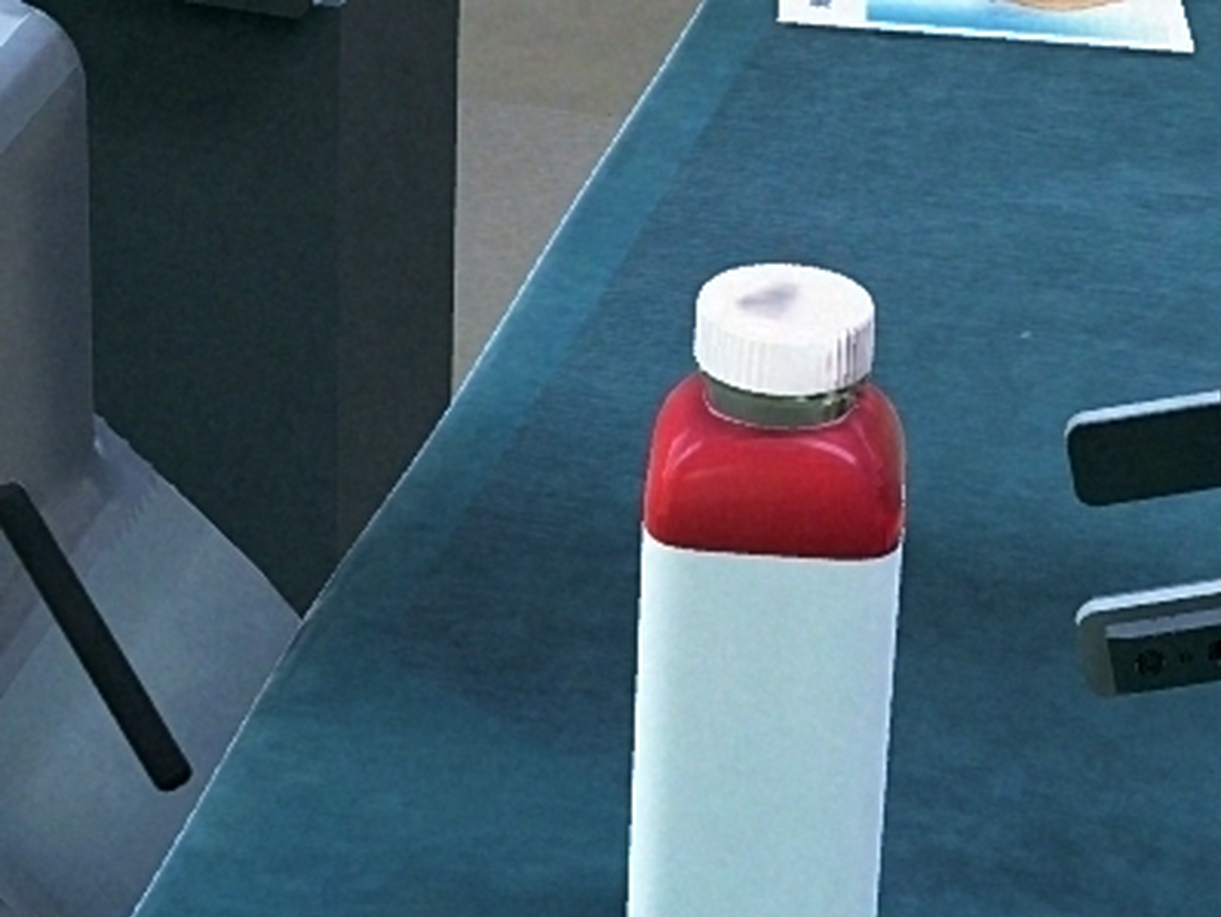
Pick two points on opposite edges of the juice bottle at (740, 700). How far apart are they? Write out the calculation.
Actual span ~ 5.7 cm
Opposite edges: (638, 695), (889, 708)
Span in pixels = sqrt((889 - 638)**2 + (708 - 695)**2) = 251 px
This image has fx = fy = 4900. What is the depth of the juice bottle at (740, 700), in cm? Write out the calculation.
Depth = focal length * actual span / span in pixels = 4900 * 5.7 / 251 = 111.3 cm
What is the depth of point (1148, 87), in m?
1.687
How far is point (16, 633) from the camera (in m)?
1.606
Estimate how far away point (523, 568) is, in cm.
135.3
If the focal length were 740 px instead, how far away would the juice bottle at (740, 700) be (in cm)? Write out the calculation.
Depth = focal length * actual span / span in pixels = 740 * 5.7 / 251 = 16.8 cm
